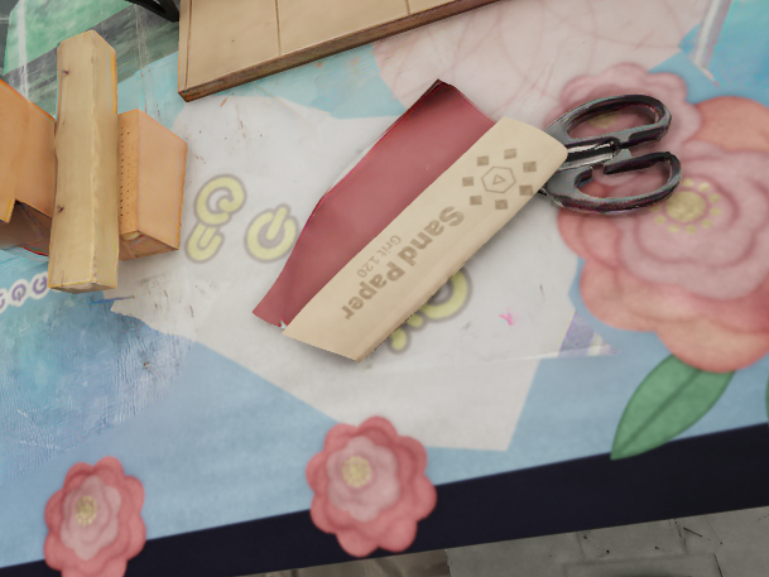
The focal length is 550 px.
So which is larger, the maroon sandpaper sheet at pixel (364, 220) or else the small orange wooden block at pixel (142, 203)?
The maroon sandpaper sheet.
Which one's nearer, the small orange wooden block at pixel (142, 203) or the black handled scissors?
The black handled scissors.
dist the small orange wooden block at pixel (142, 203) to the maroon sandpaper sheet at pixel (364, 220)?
Approximately 176 mm.
